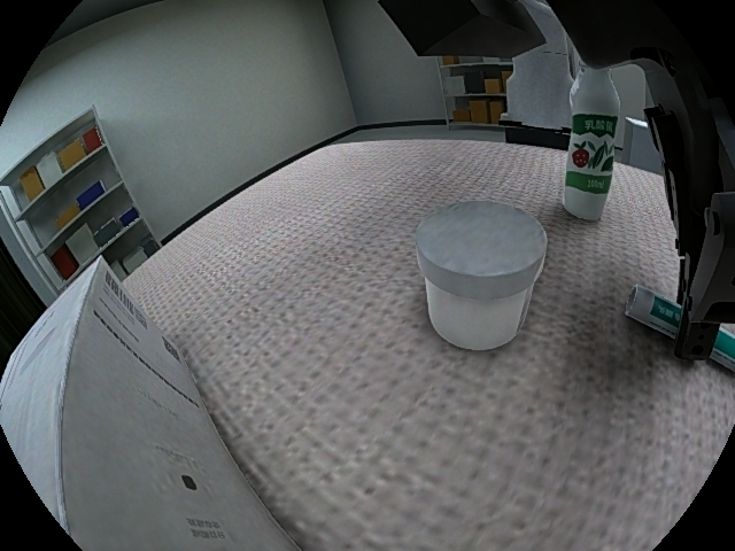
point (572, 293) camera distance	115 millimetres.
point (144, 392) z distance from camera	65 millimetres.
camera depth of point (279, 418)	104 millimetres.
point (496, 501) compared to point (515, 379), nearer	Point (496, 501).
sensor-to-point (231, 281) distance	198 millimetres.
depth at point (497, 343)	102 millimetres.
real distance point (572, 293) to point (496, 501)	106 millimetres.
